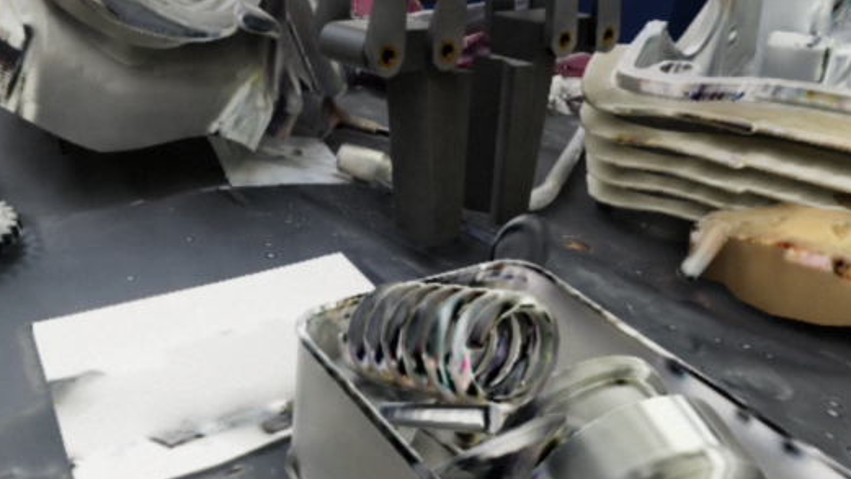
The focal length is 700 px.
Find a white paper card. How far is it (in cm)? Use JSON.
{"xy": [149, 368], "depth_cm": 17.7}
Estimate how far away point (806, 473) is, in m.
0.120
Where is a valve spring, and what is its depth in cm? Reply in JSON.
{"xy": [384, 358], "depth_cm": 13.4}
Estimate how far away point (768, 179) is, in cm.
23.6
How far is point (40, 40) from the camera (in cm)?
20.0
